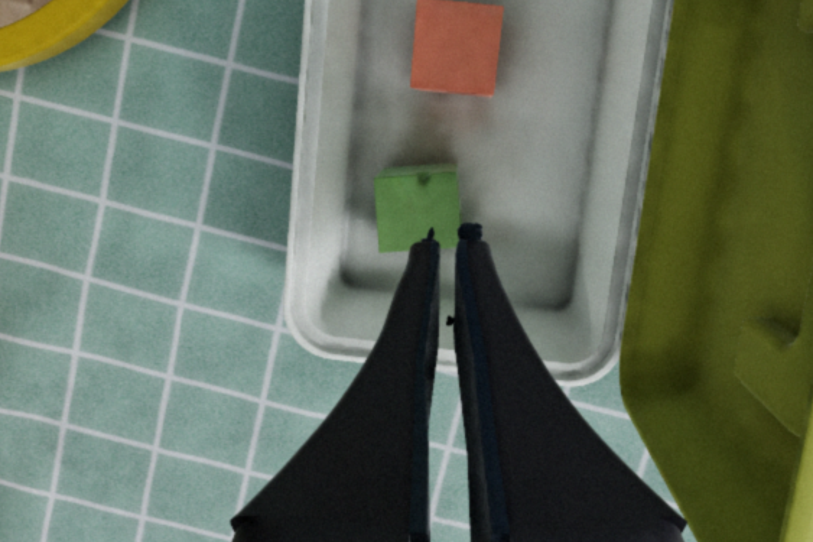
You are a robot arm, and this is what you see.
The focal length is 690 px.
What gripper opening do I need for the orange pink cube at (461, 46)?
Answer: 1.3 in.
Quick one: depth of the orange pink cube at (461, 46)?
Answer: 10.6 in.
